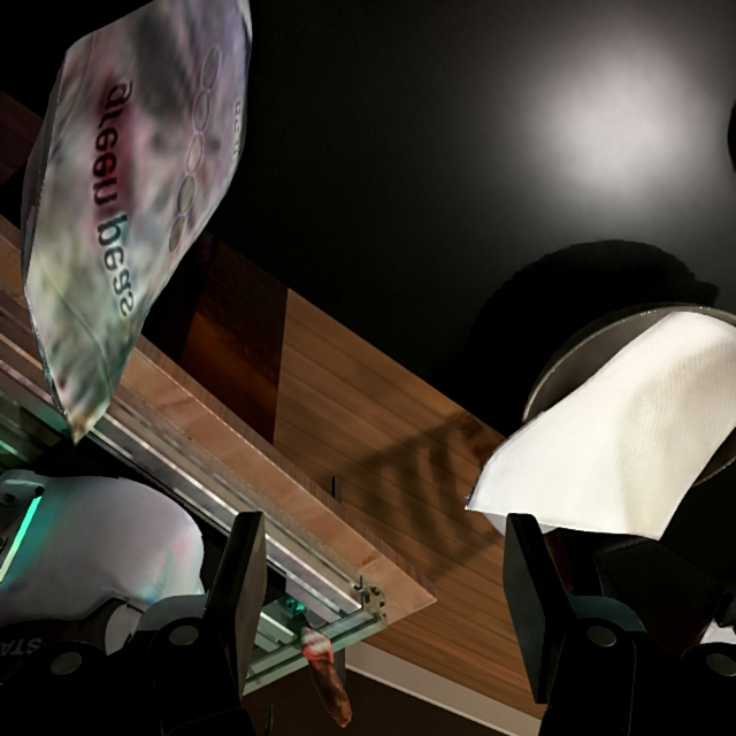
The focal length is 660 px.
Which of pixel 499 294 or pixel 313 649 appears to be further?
pixel 313 649

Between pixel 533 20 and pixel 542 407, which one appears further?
pixel 542 407

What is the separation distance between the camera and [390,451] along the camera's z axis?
5.089ft

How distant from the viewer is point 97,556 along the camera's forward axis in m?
0.424

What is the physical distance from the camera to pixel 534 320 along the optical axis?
455mm

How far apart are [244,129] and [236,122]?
2.0 centimetres

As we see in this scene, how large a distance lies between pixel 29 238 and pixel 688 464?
1.431 feet

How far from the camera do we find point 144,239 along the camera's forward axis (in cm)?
28.1

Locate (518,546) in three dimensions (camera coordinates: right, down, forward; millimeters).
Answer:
(33, 39, 145)

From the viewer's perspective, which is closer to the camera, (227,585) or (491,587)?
(227,585)

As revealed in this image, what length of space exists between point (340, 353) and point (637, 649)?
4.166 ft

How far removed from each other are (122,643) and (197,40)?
331mm

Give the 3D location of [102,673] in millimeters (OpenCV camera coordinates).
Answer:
(-43, 50, 108)

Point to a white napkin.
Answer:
(583, 470)

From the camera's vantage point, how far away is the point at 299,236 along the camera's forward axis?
41.1cm

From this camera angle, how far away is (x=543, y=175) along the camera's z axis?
0.395 metres

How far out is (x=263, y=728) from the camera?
1.600 m

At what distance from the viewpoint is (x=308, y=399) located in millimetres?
1449
